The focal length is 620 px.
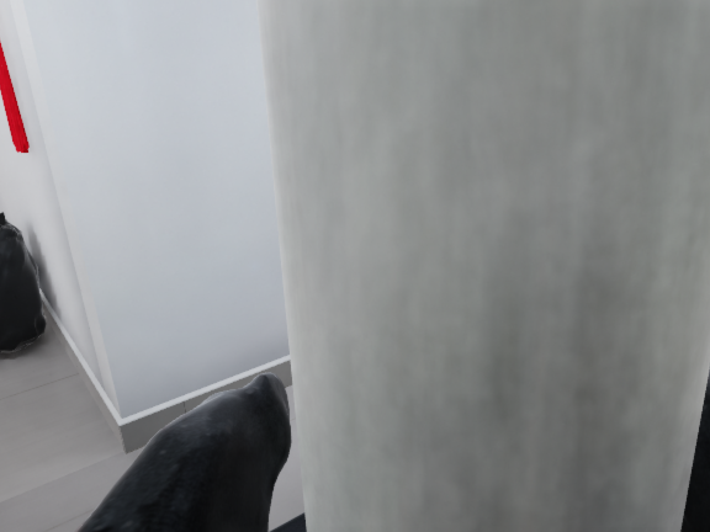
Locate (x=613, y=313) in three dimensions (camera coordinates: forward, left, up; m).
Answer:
(0.035, -0.015, -0.003)

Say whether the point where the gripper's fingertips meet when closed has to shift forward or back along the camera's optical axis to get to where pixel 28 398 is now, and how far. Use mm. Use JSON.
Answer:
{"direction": "forward", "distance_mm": 1684}

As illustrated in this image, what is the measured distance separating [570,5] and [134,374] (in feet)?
5.208

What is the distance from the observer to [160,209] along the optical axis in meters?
1.418

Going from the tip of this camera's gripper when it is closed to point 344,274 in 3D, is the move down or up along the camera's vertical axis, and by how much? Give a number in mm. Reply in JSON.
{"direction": "up", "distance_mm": 18}

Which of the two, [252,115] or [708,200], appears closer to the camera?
[708,200]

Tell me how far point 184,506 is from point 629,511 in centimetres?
4.2

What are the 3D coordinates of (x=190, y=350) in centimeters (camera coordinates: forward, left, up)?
(156.6, 40.6, -21.0)

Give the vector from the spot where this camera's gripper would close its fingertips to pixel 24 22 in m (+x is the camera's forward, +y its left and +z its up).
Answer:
(1.107, 0.636, 0.477)

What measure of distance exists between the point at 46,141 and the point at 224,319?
0.569 metres

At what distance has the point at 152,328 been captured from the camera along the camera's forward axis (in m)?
1.491

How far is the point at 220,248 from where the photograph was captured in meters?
1.529

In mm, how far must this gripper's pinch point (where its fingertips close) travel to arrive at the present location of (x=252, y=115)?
1447

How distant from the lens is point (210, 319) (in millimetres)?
1572

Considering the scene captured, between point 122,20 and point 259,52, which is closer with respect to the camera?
point 122,20

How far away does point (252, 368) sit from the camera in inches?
66.49

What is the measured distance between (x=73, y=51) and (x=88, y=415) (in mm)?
948

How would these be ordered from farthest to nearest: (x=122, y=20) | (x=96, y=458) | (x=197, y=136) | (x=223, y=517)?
(x=96, y=458) > (x=197, y=136) > (x=122, y=20) > (x=223, y=517)

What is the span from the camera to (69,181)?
1294mm

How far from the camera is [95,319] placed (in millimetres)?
1444

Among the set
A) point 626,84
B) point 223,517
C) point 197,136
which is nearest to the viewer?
point 626,84

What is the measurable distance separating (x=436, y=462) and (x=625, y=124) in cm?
2.4

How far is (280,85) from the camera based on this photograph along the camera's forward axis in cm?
3.9

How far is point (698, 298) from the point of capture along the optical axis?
1.51 inches

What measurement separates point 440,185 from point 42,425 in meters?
1.868

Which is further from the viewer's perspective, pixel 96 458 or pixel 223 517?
pixel 96 458

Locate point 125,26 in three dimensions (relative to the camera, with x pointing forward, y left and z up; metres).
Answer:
(1.266, 0.457, 0.478)
